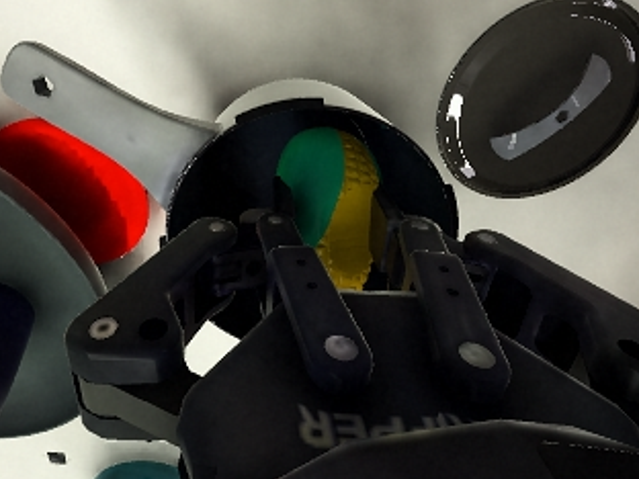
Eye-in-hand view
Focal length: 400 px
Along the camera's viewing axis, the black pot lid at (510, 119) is 22.7 centimetres out.
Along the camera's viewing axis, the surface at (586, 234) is 29.8 centimetres out.
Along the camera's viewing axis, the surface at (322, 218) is 15.0 centimetres out.
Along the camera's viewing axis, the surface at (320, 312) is 8.7 centimetres out.
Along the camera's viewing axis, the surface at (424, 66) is 21.3 centimetres out.
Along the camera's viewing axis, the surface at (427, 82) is 21.9 centimetres out.
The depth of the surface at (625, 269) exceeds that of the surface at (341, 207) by 16.9 centimetres.
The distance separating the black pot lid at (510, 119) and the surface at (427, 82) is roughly 4.8 centimetres.
